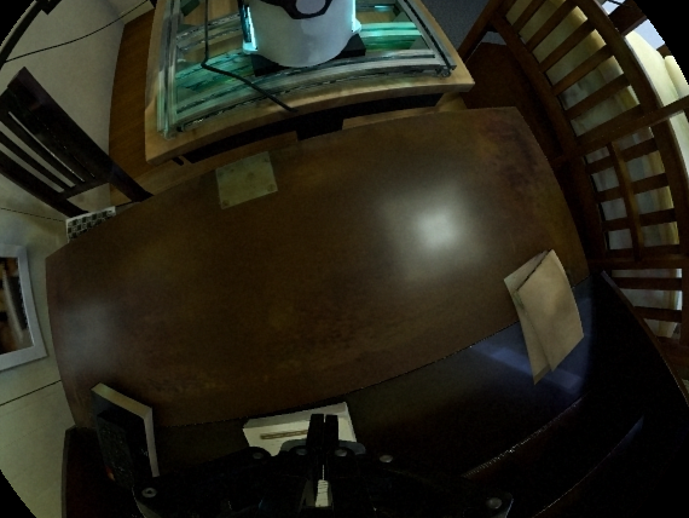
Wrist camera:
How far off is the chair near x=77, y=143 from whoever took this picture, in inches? 13.3
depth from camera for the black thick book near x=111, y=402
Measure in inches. 9.3
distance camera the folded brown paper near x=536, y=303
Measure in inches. 12.3
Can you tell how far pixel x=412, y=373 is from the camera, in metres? 0.303
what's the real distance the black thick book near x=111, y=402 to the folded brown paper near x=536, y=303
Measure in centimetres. 60.4
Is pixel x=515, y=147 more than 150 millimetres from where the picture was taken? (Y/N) Y
